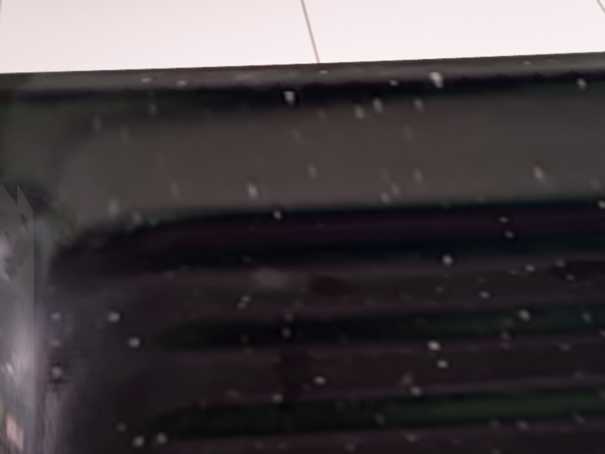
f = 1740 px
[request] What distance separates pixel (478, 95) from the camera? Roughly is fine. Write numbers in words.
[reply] Forty-seven centimetres.
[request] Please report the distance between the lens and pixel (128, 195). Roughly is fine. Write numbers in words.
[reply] Forty-six centimetres.
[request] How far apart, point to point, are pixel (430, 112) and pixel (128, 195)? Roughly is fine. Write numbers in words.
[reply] Eight centimetres.
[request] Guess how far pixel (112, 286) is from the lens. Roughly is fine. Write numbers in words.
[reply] Forty-five centimetres.
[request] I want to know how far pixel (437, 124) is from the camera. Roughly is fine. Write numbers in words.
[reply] Forty-seven centimetres.
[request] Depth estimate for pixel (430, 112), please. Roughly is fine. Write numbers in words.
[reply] Forty-seven centimetres.
